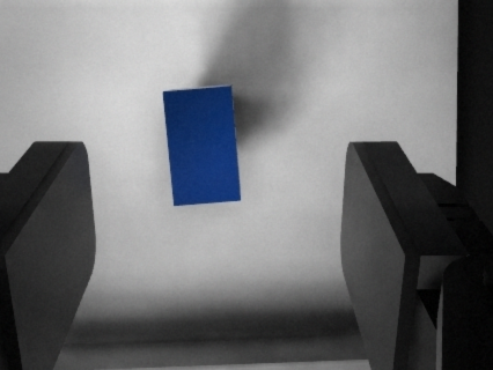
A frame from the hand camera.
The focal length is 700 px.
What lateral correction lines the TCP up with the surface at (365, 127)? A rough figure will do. Right by 0.03 m.
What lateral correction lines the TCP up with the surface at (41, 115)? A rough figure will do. Left by 0.04 m.
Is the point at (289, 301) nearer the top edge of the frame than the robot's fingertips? No.
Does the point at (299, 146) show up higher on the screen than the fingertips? Yes.
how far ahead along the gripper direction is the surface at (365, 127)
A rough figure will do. 0.05 m.
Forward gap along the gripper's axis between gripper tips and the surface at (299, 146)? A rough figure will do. 0.05 m.
